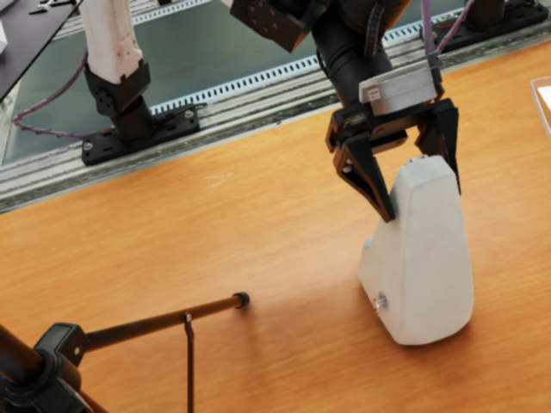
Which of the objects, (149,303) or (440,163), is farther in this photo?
(149,303)

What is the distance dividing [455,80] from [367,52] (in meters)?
0.419

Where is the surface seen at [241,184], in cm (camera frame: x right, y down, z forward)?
(-4.9, -3.2, 74.8)

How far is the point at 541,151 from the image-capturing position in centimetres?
67.2

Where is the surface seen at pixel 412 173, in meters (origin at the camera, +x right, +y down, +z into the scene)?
(0.110, -0.027, 0.413)

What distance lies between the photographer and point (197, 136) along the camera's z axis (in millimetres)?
844

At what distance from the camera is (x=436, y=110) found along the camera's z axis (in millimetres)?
442

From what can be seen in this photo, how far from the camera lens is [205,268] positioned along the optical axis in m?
0.659

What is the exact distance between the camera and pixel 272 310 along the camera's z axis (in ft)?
1.961

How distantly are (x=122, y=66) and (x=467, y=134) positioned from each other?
0.490 m

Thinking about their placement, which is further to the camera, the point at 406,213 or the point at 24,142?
the point at 24,142

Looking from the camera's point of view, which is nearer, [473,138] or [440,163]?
[440,163]

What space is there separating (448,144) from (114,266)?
46.4 centimetres

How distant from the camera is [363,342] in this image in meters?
0.549

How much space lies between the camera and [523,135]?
0.697 m

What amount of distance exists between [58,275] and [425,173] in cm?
52.3

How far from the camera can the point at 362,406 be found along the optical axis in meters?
0.504
